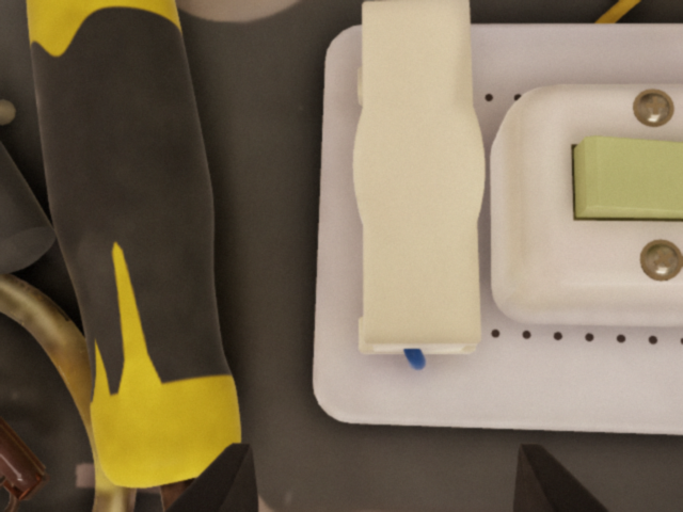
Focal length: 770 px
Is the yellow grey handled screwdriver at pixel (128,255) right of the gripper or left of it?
left

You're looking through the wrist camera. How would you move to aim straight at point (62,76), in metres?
left: 0.071 m, up: 0.035 m

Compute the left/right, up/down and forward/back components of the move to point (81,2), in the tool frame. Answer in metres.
left: 0.068 m, up: 0.048 m, forward: 0.093 m

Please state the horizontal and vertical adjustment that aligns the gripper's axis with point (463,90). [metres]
right: 0.014 m, up: 0.040 m

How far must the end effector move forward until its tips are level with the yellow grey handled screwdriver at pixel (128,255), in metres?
0.058 m

